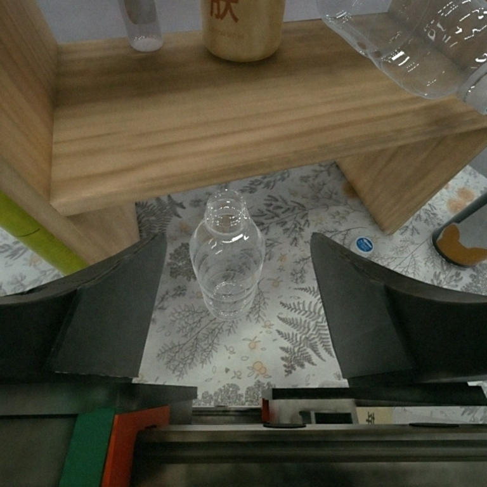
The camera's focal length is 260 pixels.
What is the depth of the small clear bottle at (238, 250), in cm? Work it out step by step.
True size ≈ 6.2 cm
Edges: (192, 266), (264, 242)
Apparent size = sqrt((264 - 192)^2 + (266 - 242)^2) = 76 px
Distance = focal length * true size / apparent size = 260 * 6.2 / 76 = 21.2 cm
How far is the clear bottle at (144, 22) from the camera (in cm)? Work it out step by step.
True size ≈ 3.1 cm
Edges: (125, 27), (159, 20)
Apparent size = sqrt((159 - 125)^2 + (27 - 20)^2) = 35 px
Distance = focal length * true size / apparent size = 260 * 3.1 / 35 = 23.0 cm
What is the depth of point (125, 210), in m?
0.339
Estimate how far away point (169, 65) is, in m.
0.232
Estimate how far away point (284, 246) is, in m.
0.391
